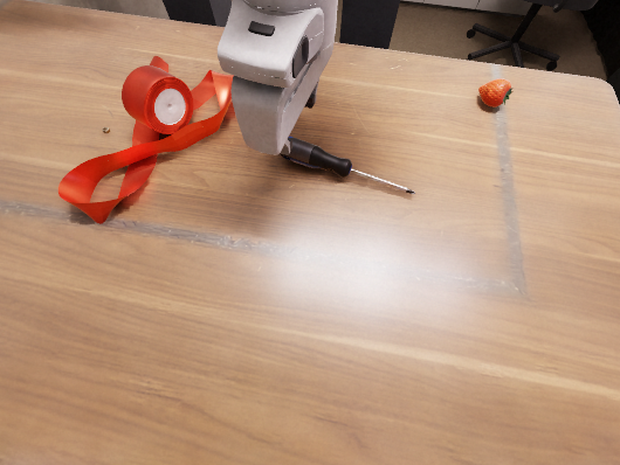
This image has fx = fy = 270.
How far does the red ribbon at (140, 89) lie from the point of view of this shot? 38.7 cm or so.
Quick one: depth of pixel (432, 324)? It's roughly 32.5 cm from the lens.
What is the Euclidean distance between the screwdriver at (300, 153) and pixel (123, 302)? They're about 29.9 cm apart.
Which has the lower depth value, pixel (322, 261) or pixel (486, 75)? Pixel (322, 261) is in front.
distance from the red ribbon at (140, 89) to pixel (6, 463)? Around 44.1 cm.
What's the distance to the screwdriver at (300, 153) from the camera position? 40.2 cm.
Give an estimate of the distance between pixel (322, 261) and pixel (323, 196). Best guess: 10.0 cm.
Tell me the distance from the camera to pixel (6, 463). The camera is 27.8 cm from pixel (6, 463).
